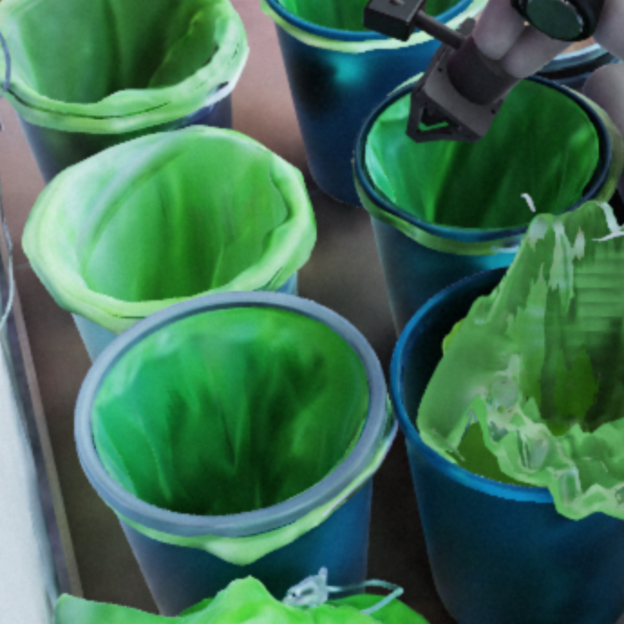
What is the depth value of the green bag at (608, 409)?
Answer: Approx. 1.38 m.
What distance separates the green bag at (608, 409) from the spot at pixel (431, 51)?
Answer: Approx. 0.52 m.
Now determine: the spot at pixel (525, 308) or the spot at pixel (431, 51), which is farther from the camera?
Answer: The spot at pixel (431, 51).
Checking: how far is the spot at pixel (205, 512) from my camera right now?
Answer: Approx. 1.51 m.
